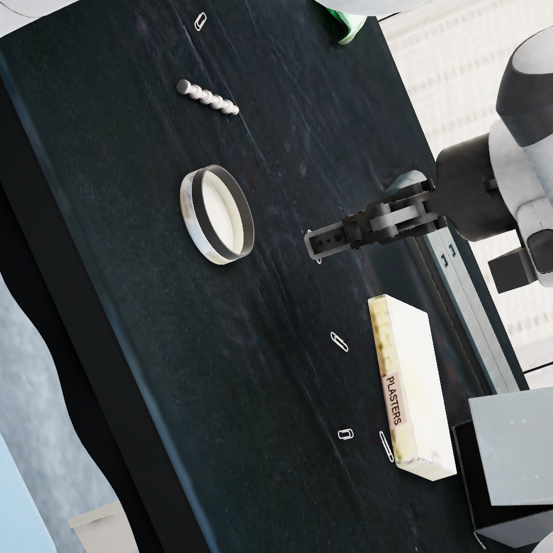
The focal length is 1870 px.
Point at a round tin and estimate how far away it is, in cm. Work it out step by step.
Location: (213, 221)
Edges: (199, 169), (234, 260)
Size in pixels = sqrt((234 - 199)^2 + (260 - 169)^2) = 97 px
Actual size ≈ 7.3 cm
Depth = focal length * actual size / size in pixels = 1870 * 7.3 / 97 = 140.7 cm
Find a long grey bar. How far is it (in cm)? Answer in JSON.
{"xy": [461, 326], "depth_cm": 177.1}
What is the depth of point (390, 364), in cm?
160.2
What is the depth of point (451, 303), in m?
1.766
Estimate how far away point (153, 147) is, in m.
1.377
